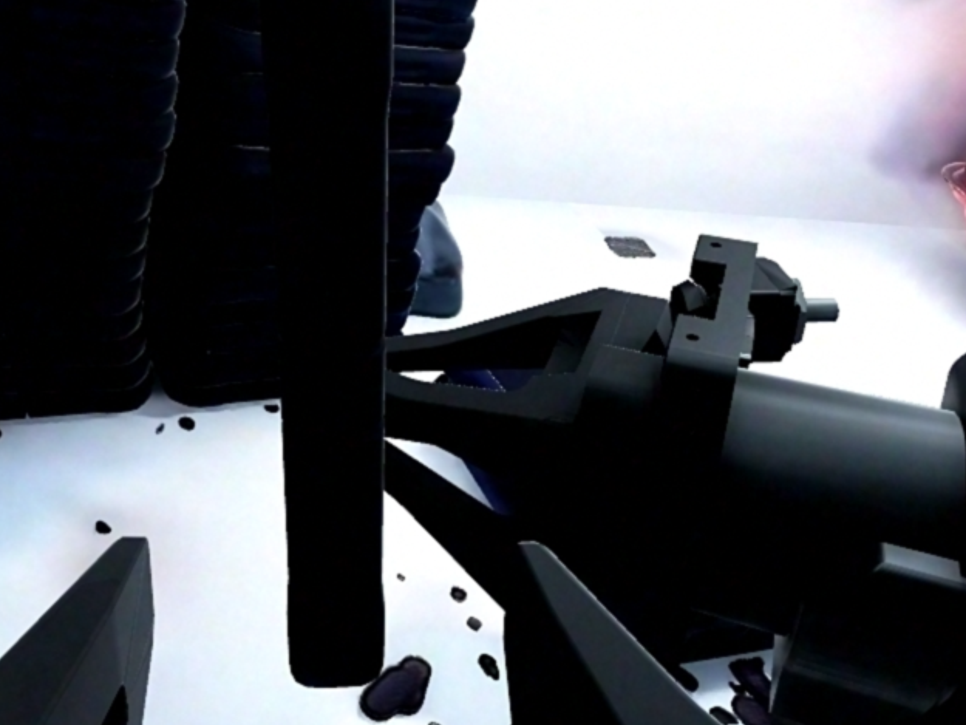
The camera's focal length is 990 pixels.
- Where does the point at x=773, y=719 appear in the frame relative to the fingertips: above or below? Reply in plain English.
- In the frame, the point at x=773, y=719 is below the fingertips.
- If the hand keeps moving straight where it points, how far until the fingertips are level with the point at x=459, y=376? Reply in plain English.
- Roughly 36.8 cm ahead of the tips.
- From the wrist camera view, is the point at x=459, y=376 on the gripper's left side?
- No.
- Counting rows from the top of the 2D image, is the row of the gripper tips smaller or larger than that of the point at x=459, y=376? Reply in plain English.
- The row number is larger for the gripper tips.
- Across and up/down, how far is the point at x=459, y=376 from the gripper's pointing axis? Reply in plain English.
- Shift 6.6 cm right and 22.3 cm down.
